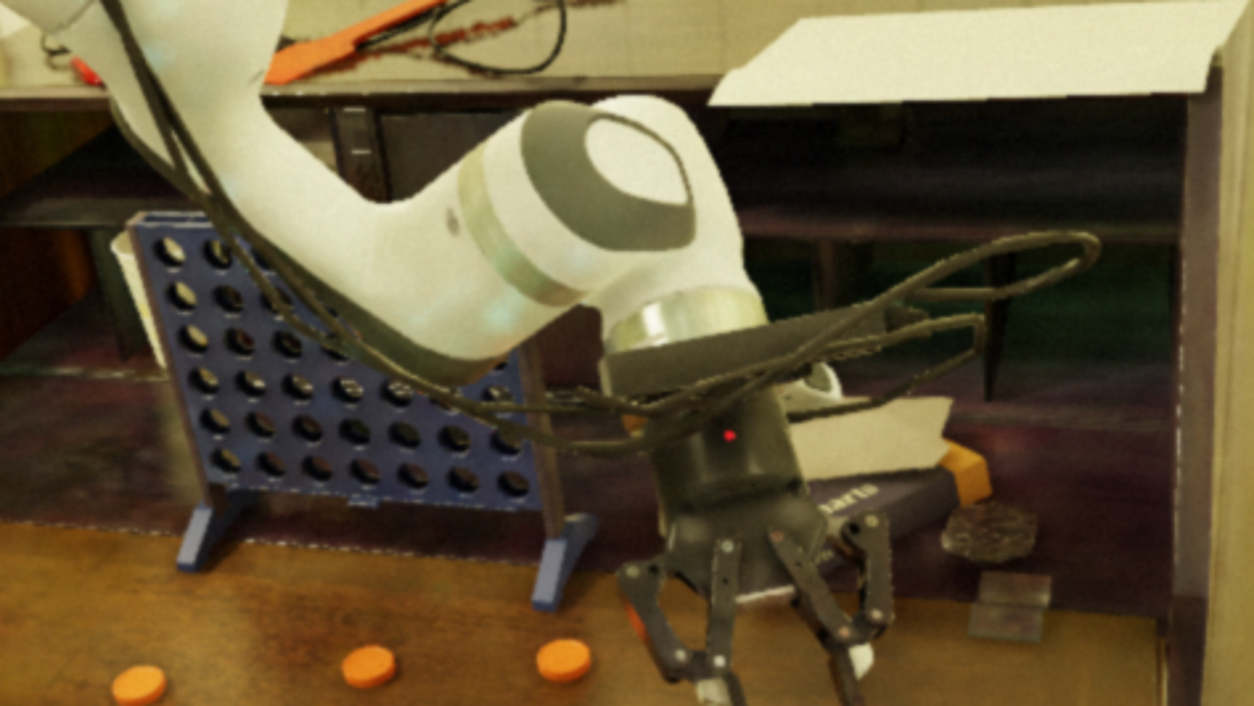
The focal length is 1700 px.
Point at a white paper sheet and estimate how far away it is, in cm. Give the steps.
Pixel: (998, 48)
Edges: (746, 65), (1222, 44)
Span in the image = sqrt((1222 - 746)^2 + (65 - 44)^2) = 476 px
Actual span ≈ 30.5 cm
Distance from the camera = focal length * actual span / span in the image = 1700 * 30.5 / 476 = 108.9 cm
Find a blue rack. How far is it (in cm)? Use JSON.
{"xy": [387, 413], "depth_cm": 107.7}
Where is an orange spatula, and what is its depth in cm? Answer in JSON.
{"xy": [342, 43], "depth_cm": 131.9}
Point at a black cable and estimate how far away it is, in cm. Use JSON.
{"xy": [421, 19], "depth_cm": 132.8}
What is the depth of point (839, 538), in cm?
85.2
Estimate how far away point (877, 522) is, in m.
0.85
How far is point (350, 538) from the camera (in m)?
1.17
